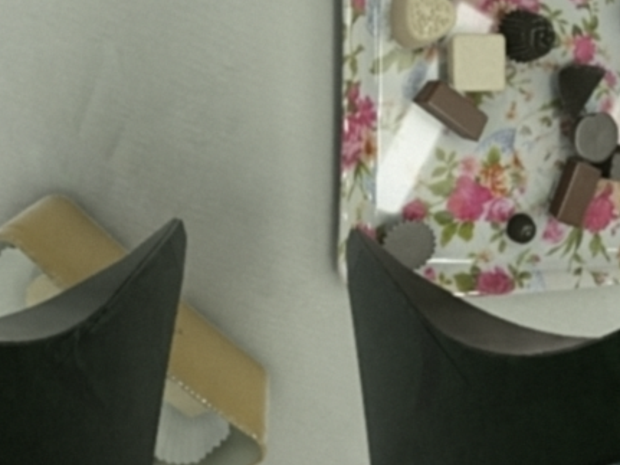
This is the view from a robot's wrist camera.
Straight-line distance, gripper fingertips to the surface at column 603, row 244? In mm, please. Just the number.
237

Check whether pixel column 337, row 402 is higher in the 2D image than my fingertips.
no

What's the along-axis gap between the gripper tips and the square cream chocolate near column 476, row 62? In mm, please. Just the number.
97

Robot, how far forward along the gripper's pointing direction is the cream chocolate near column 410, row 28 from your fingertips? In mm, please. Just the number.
102

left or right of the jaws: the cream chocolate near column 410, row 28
right

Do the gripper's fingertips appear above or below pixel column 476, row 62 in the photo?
below

